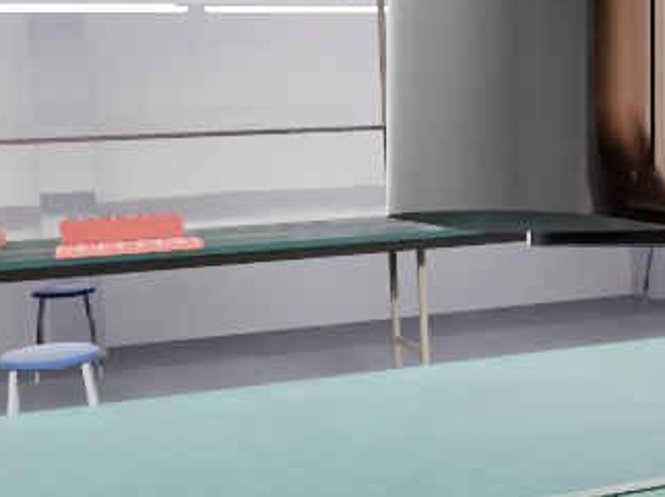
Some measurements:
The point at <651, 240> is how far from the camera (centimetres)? Its depth is about 6.5 cm.
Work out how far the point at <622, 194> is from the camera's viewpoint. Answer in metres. Approximately 0.048 m.
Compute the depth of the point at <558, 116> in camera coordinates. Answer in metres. Depth: 0.044 m.
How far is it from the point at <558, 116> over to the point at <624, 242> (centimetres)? ~2.5 cm
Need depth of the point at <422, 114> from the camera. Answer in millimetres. 45 mm from the camera.
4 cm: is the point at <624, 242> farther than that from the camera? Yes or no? Yes.
